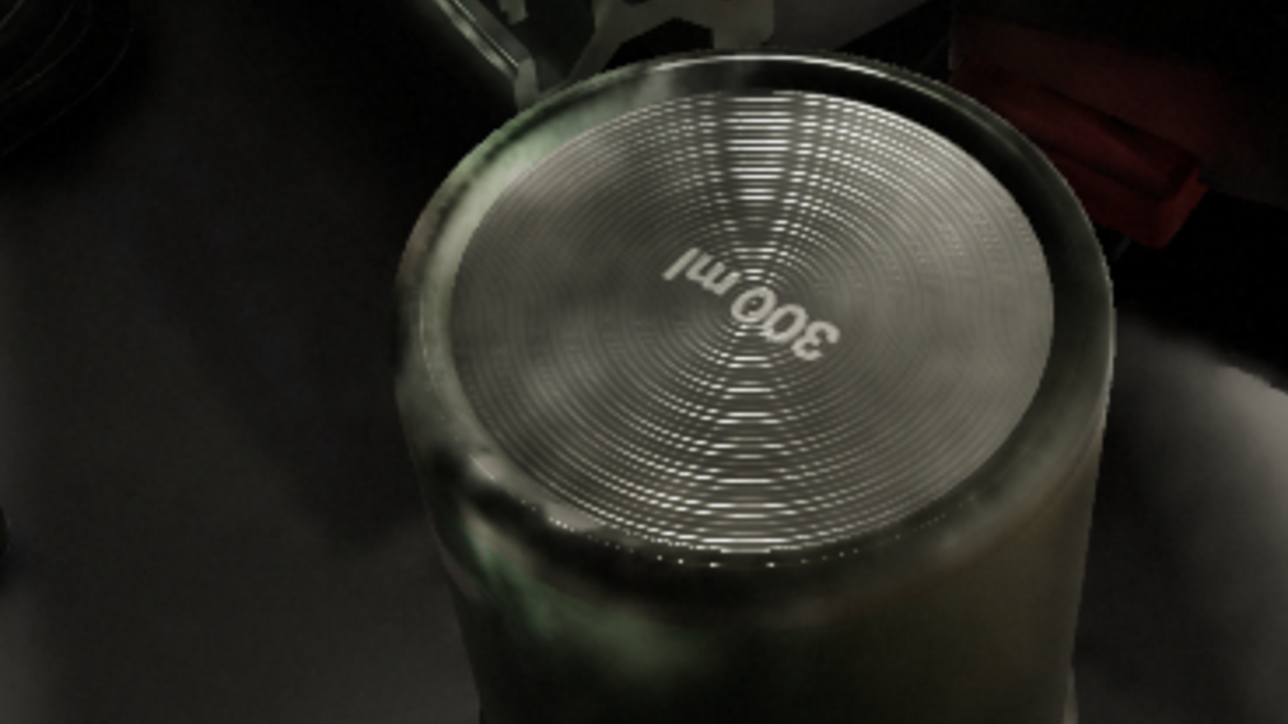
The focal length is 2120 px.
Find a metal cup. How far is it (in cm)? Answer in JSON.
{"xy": [701, 382], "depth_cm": 17.0}
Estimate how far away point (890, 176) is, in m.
0.185
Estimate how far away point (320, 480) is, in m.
0.246
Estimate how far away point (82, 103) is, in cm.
28.7
